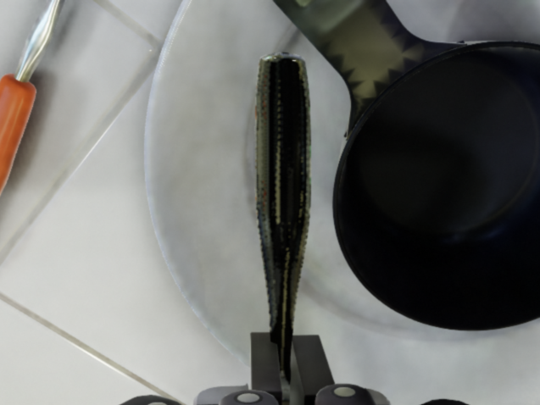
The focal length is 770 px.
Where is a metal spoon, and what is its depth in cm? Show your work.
Location: (274, 204)
Opposite edges: (257, 229), (308, 229)
Size in the image = 308 - 257 = 51 px
True size ≈ 1.2 cm
Depth = focal length · true size / size in the image = 770 · 1.2 / 51 = 18.1 cm
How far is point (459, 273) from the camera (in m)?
0.26
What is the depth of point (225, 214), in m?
0.25
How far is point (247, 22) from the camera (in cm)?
22.5
